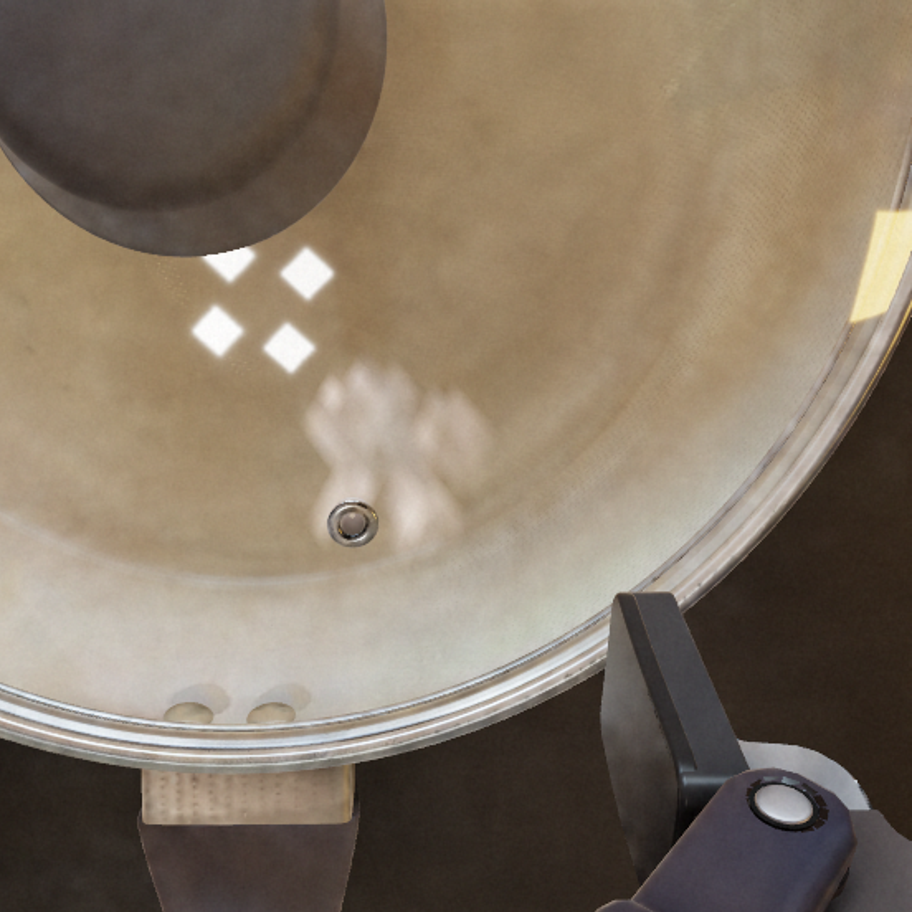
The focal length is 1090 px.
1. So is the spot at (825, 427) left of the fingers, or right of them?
right
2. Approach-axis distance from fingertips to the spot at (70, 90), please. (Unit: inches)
1.0 in
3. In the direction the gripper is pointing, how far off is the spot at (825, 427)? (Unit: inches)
2.3 in
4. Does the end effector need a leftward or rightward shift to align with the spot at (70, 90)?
left
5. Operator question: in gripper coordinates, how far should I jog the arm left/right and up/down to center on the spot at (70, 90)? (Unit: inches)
1.1 in to the left / 2.5 in up
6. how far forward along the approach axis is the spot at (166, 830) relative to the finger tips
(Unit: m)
0.052 m
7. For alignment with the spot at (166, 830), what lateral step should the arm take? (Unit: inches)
1.3 in to the left
